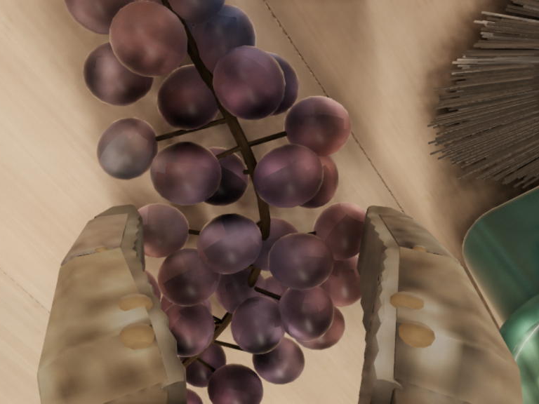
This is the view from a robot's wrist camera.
lateral correction for the dark handled brush - Right
the dark handled brush ahead of fingertips along the gripper's axis - 9 mm
